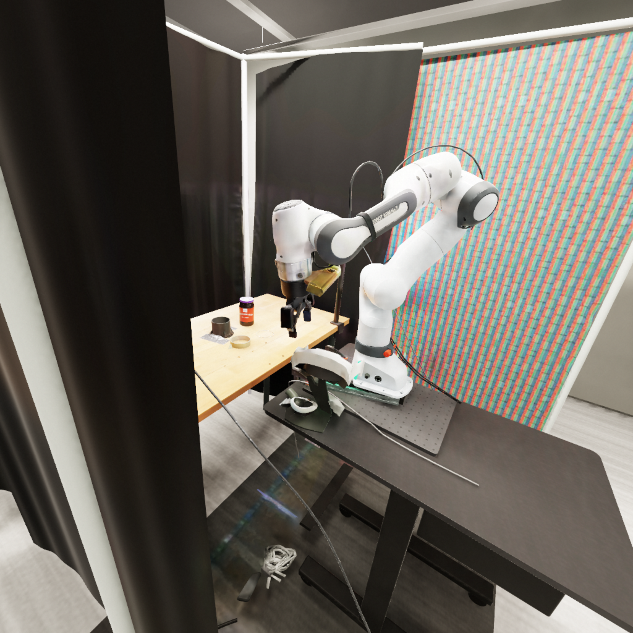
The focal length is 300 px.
camera-to-surface at (91, 309) distance - 0.42 meters.
the dark taped holder at (217, 336) depth (from camera) - 1.29 meters.
depth of the white curved shell at (322, 369) - 0.85 meters.
depth order the surface at (219, 524) vs the surface at (248, 418) - farther - The surface at (248, 418).
the surface at (273, 216) depth (from camera) - 0.68 meters.
camera-to-surface at (496, 131) distance - 1.28 meters.
dist the white curved shell at (322, 369) to the dark taped holder at (217, 336) - 0.64 meters.
camera depth of the surface at (227, 321) - 1.35 meters.
